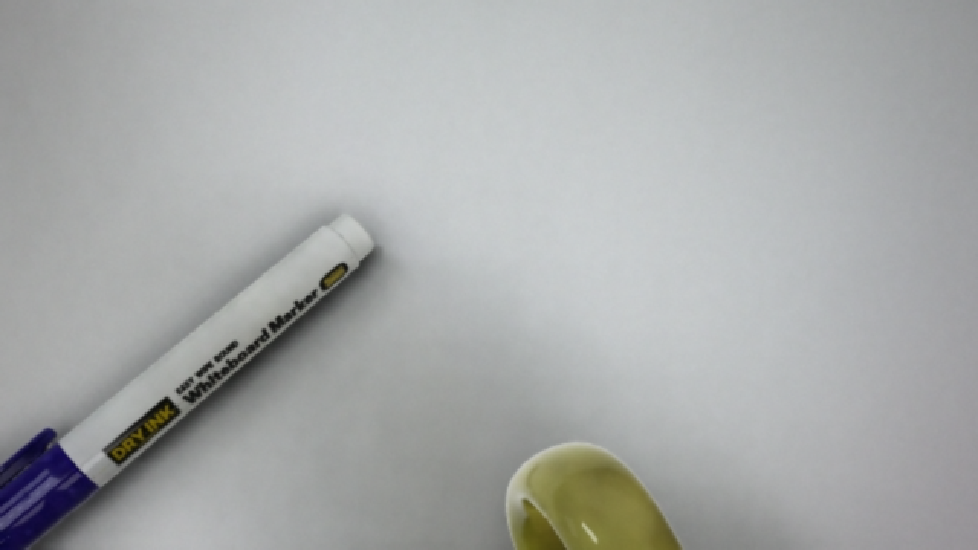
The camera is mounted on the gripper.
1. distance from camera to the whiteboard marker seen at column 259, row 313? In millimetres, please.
241 mm
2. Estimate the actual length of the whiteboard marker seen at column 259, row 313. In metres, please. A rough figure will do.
0.09 m
